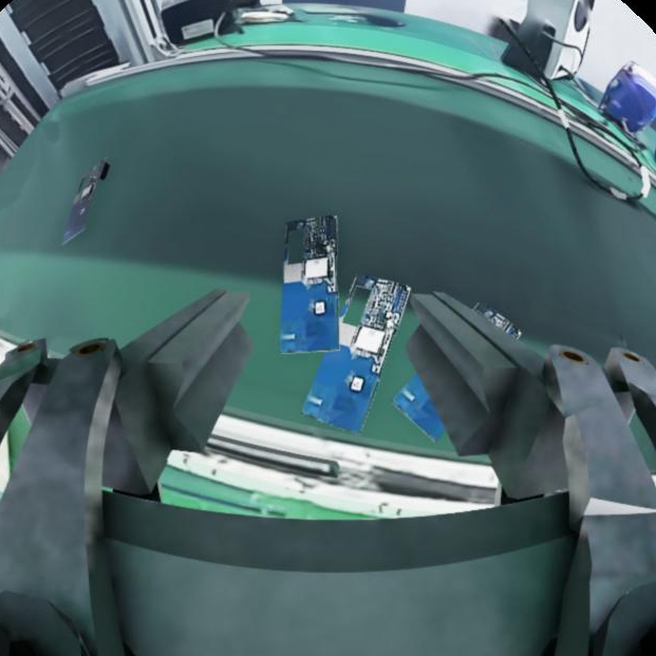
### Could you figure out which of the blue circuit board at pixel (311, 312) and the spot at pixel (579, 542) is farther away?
blue circuit board at pixel (311, 312)

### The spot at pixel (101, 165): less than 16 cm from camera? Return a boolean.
False

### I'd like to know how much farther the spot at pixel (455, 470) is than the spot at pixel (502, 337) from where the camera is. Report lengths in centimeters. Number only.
10.6

